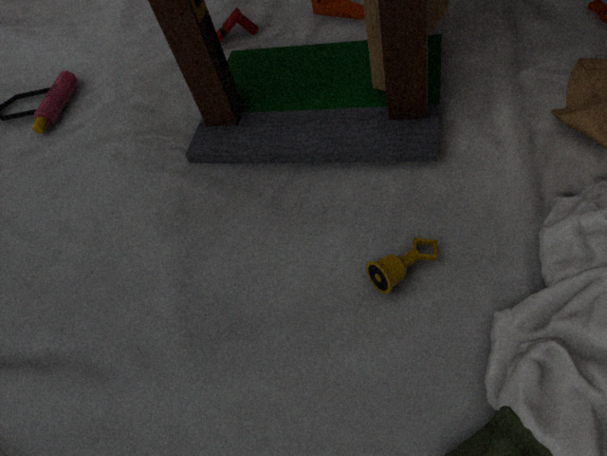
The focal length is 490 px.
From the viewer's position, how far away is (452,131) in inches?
18.47

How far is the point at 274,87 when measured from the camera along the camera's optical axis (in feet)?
1.77

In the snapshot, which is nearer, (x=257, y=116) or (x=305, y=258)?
(x=305, y=258)

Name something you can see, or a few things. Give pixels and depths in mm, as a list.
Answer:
- bell (390, 267): 360 mm
- red bar (242, 18): 620 mm
- pink cylinder (53, 109): 603 mm

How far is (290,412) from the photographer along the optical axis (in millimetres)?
330

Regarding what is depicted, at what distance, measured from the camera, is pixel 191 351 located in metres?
0.37

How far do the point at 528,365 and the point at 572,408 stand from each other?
0.099ft

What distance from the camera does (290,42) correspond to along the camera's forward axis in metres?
0.62

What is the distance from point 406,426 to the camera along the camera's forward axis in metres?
0.31

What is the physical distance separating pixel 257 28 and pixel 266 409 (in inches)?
19.23

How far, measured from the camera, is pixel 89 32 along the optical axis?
724mm

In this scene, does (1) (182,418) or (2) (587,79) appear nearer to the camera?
(1) (182,418)

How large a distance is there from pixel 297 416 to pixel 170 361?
0.351 feet

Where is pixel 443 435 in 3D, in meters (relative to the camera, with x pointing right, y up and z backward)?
(0.087, -0.129, -0.304)

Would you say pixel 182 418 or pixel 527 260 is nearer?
pixel 182 418

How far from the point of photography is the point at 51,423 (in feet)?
1.17

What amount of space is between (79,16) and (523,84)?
66.5 centimetres

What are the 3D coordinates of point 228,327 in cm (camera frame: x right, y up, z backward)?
(-5.8, -7.7, -37.9)
